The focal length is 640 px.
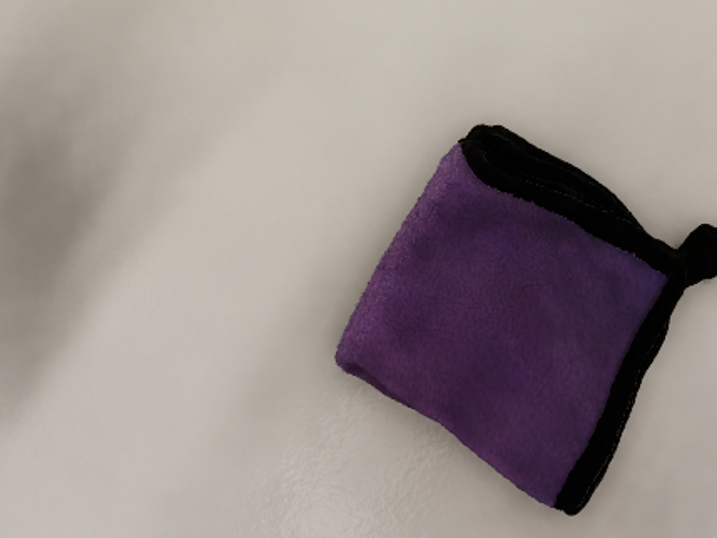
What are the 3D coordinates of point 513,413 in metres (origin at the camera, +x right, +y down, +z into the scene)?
(0.056, 0.051, 0.222)

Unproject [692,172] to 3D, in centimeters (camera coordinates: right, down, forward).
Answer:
(14.7, -3.7, 25.3)

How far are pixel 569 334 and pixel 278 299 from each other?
11.2 cm

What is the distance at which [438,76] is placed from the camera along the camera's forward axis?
0.269 m

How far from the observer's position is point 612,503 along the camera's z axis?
0.746 ft

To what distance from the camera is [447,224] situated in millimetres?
235

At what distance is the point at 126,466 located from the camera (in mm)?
240

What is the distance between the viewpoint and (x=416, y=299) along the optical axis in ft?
0.776

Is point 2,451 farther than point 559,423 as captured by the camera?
Yes

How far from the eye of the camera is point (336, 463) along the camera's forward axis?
0.778 ft

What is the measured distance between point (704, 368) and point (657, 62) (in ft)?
0.441

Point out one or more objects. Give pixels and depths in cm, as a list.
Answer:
- purple rag [467,294]: 23.2 cm

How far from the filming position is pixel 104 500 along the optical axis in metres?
0.237

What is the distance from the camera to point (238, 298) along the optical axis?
0.831ft

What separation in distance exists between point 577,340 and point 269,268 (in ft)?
0.401

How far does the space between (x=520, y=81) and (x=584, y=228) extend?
0.074 meters
